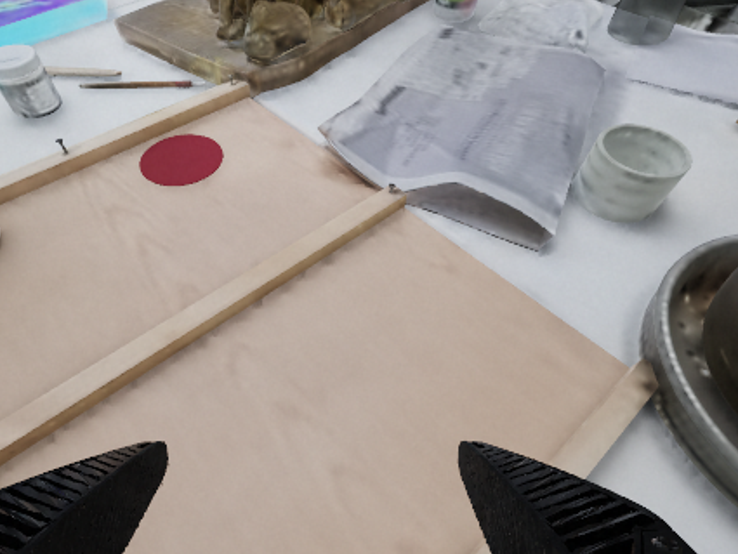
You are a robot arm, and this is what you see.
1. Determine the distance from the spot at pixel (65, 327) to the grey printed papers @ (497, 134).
0.463 m
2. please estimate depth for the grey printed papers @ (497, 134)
0.486 m
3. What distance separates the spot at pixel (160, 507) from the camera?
0.237 m
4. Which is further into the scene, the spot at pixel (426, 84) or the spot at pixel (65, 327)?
the spot at pixel (426, 84)
